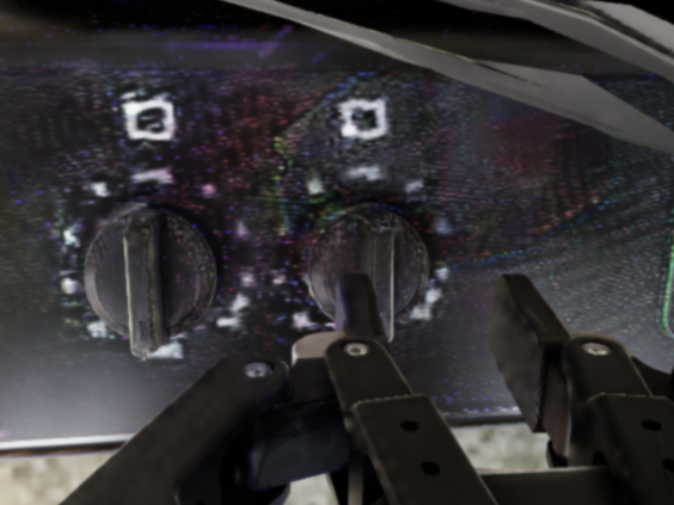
**How much farther into the scene does the surface at (151, 5) lie than the surface at (201, 393)?**
Depth-wise, the surface at (151, 5) exceeds the surface at (201, 393) by 5in.

**Give me the depth of the burner knob @ (173, 265).**
The burner knob @ (173, 265) lies at roughly 9in from the camera.

**Please tell me the depth of the surface at (526, 49) as seen from the camera.**
The estimated depth of the surface at (526, 49) from the camera is 9in.

